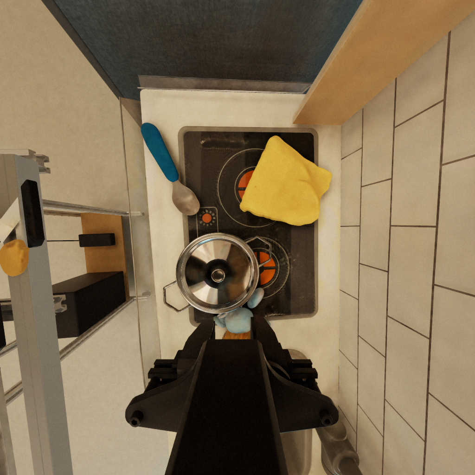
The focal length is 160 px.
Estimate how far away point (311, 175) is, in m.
0.218
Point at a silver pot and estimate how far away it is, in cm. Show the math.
Position in the image: (181, 260)
Opposite edges: (180, 254), (253, 292)
Span in pixels = sqrt((253 - 180)^2 + (292 - 254)^2) = 82 px
Physical span: about 10.2 cm
Depth = focal length * physical span / span in pixels = 160 * 10.2 / 82 = 19.9 cm
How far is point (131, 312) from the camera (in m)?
0.896
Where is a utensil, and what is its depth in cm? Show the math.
Position in the image: (180, 195)
Opposite edges: (142, 124), (193, 214)
Span in pixels = sqrt((193 - 142)^2 + (214 - 124)^2) = 103 px
Physical span: about 13.1 cm
Depth = focal length * physical span / span in pixels = 160 * 13.1 / 103 = 20.3 cm
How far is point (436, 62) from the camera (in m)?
0.127
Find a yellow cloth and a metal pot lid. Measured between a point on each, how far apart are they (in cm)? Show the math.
Yellow cloth: at (282, 192), depth: about 20.9 cm
Metal pot lid: at (223, 264), depth: about 19.5 cm
Gap in the image plane: about 12.0 cm
Depth gap = 20.9 - 19.5 = 1.4 cm
Total distance = sqrt(gap in the image plane^2 + depth gap^2) = sqrt(12.0^2 + 1.4^2) = 12.1 cm
